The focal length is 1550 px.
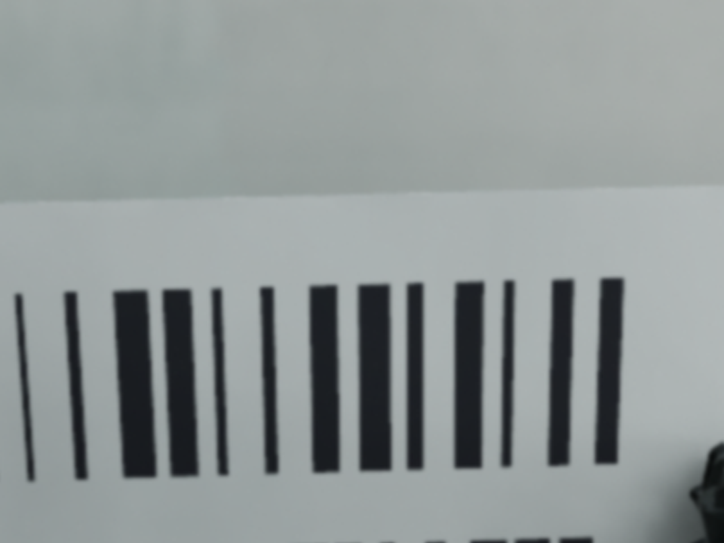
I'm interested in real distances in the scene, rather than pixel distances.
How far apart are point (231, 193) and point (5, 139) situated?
0.073 ft

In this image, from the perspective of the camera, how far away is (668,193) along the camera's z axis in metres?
0.086

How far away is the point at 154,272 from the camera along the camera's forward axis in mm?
85

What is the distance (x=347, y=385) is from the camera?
87mm

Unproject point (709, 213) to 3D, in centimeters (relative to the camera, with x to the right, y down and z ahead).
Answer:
(1.9, -0.3, 8.6)

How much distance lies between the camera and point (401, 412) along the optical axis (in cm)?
8.8

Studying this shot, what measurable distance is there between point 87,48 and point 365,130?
1.06 inches

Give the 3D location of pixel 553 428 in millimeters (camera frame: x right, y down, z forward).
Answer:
(11, 9, 88)

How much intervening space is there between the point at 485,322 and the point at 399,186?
2.59 inches

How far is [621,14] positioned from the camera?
13.7 centimetres

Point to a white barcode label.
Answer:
(281, 464)

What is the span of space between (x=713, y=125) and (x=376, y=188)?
0.032 metres

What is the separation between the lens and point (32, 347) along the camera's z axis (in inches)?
3.37

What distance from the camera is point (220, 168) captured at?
148 mm

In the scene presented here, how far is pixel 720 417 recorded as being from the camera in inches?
3.51
